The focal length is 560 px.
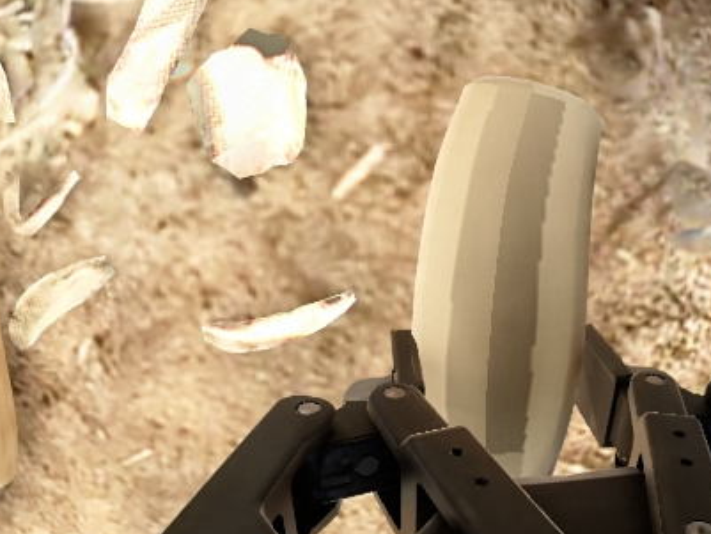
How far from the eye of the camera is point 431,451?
8.9 cm

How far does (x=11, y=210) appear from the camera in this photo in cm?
19.8

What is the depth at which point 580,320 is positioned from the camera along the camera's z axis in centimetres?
13.4

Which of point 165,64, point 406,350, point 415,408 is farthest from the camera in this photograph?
point 165,64

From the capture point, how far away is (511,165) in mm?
122

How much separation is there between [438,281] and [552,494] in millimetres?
63

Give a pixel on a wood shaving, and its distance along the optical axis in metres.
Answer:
(263,91), 0.182 metres

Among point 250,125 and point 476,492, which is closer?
point 476,492

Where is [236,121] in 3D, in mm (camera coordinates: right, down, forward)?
(-41, -50, 186)

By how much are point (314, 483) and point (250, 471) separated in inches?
0.95

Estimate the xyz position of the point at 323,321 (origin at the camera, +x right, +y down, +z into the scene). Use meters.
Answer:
(-0.012, 0.020, 0.204)

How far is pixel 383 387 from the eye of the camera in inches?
4.68

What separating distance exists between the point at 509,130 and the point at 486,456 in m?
0.07

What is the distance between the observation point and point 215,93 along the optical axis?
0.18 metres

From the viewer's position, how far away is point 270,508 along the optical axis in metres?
0.09

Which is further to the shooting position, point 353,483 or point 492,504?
point 353,483

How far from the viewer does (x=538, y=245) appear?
0.12 metres

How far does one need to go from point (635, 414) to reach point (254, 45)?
0.16m
